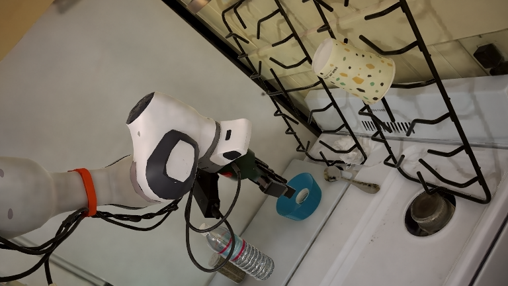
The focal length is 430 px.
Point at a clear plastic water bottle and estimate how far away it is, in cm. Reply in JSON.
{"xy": [254, 259], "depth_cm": 93.5}
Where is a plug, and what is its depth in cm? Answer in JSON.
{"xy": [483, 53], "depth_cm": 63.3}
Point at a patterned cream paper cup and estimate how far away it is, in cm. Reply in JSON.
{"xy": [343, 61], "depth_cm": 64.7}
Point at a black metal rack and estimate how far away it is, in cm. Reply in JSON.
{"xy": [404, 4], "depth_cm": 56.8}
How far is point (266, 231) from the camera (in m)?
1.093
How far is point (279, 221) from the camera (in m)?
1.073
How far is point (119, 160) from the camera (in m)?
0.756
